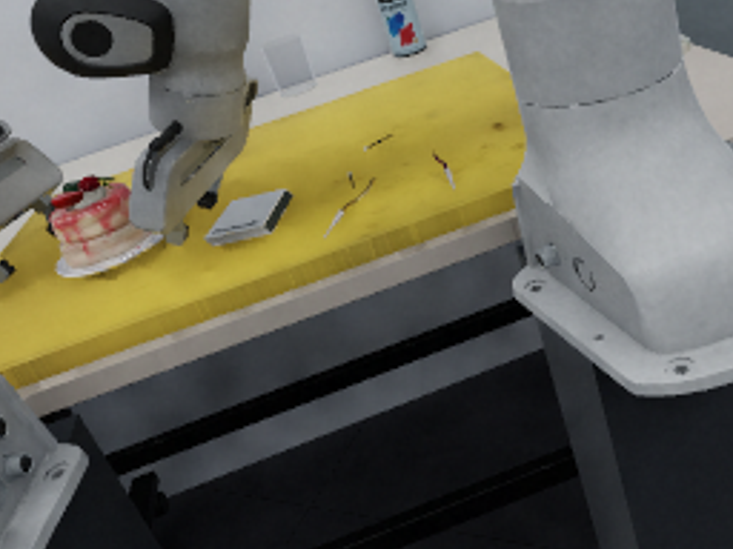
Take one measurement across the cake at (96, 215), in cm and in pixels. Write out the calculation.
Real size ≈ 9.8 cm
Edges: (84, 177), (114, 267)
Apparent size = √((114 - 84)² + (267 - 177)²) = 95 px
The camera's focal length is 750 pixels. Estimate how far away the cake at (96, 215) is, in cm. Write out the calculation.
Depth = focal length · real size / apparent size = 750 · 9.8 / 95 = 77.4 cm
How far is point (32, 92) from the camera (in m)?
1.306
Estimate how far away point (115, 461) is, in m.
1.343
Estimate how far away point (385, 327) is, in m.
1.628
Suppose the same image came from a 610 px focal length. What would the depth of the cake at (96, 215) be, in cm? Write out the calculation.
Depth = focal length · real size / apparent size = 610 · 9.8 / 95 = 62.9 cm
